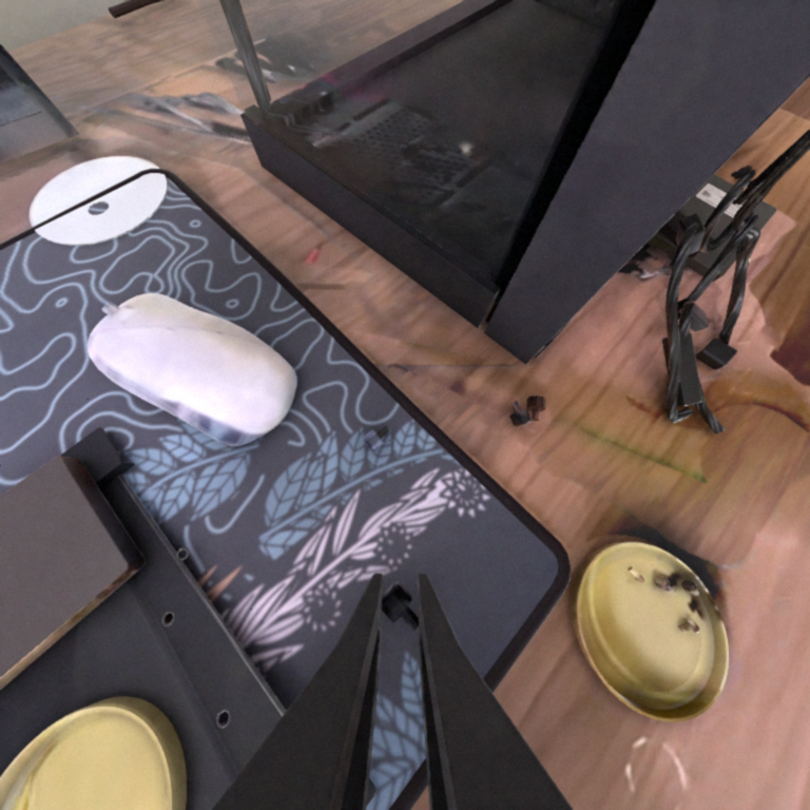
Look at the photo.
Q1. Does reaching the white mouse @ (240, 374) mean moving the hand left or right? Answer in a sentence.
A1. To line up with the white mouse @ (240, 374), the gripper must shift left.

Q2. wrist view, how much up or down to line the jaws with the round gold dish @ (633, 661)? Answer in a sentence.
A2. Looking through the wrist camera, the vertical separation between the gripper's forward line and the round gold dish @ (633, 661) is 5.9 cm down.

Q3. How far does the hand have to reach forward to get level with the black power cable @ (686, 369)? Answer in a sentence.
A3. Ignoring sideways offset, the black power cable @ (686, 369) is ahead of the fingertips along the tool axis by 8.1 cm.

Q4. Which is nearer the fingertip pads, the white round disc @ (118, 222) or the black cables @ (754, 200)? Answer in a sentence.
A4. Measured against the white round disc @ (118, 222) and the black cables @ (754, 200), the gripper tips sit closer to the black cables.

